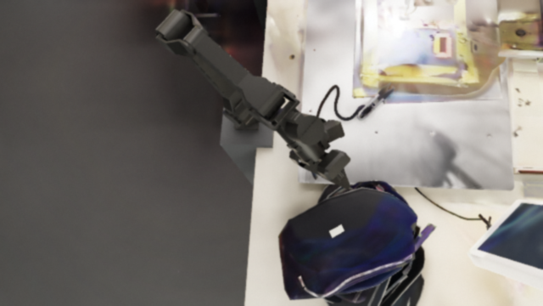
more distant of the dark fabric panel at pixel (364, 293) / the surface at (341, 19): The surface at (341, 19)
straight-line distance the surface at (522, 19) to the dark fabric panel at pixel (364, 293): 803 mm
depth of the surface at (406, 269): 1109 mm
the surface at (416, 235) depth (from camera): 1137 mm
